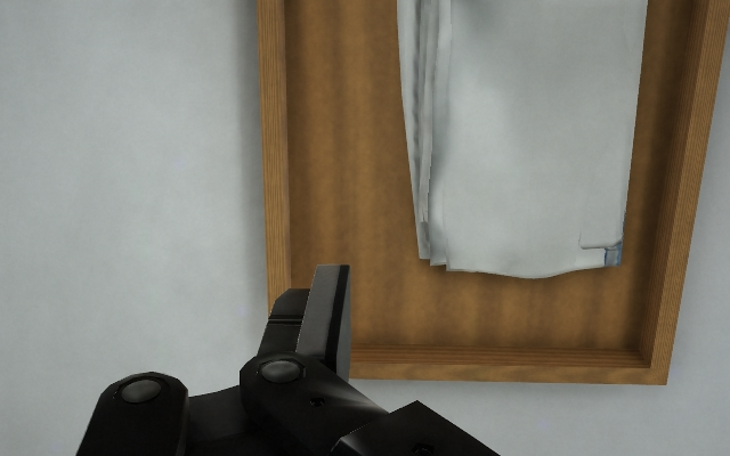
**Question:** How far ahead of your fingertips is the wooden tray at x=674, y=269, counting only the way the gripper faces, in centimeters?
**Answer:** 13.8 cm

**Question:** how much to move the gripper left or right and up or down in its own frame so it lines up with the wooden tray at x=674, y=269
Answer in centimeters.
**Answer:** right: 8.3 cm / down: 5.7 cm

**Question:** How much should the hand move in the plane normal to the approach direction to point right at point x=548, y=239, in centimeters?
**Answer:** right: 3.3 cm / down: 4.8 cm

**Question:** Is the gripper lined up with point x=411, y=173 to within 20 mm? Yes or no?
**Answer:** no

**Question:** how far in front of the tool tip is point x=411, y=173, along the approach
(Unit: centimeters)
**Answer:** 15.5 cm

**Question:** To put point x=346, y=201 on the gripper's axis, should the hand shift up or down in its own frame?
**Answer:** down

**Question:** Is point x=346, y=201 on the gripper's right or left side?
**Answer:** left

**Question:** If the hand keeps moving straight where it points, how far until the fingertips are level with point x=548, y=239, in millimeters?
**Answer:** 145 mm

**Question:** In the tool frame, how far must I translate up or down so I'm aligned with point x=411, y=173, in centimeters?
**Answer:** down: 2.3 cm

